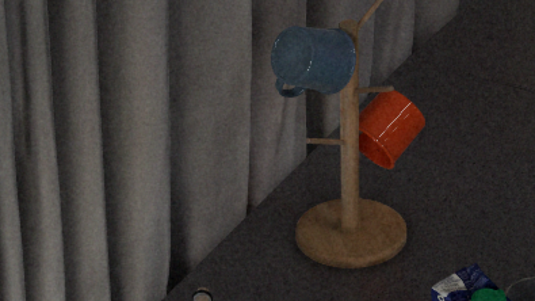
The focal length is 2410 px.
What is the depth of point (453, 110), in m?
3.063
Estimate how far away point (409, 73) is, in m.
3.142
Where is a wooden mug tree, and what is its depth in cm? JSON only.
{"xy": [344, 225], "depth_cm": 283.2}
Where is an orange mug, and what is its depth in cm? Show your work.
Location: (385, 128)
Edge pixels: (363, 109), (409, 144)
Size in the image = √((409 - 363)² + (144 - 109)²) = 58 px
True size ≈ 6.6 cm
Distance from the camera = focal length · true size / size in the image = 2410 · 6.6 / 58 = 274.2 cm
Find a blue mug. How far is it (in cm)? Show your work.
Location: (333, 50)
Edge pixels: (270, 61), (356, 61)
Size in the image = 356 - 270 = 86 px
True size ≈ 9.4 cm
Distance from the camera = focal length · true size / size in the image = 2410 · 9.4 / 86 = 263.4 cm
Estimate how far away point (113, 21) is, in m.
2.526
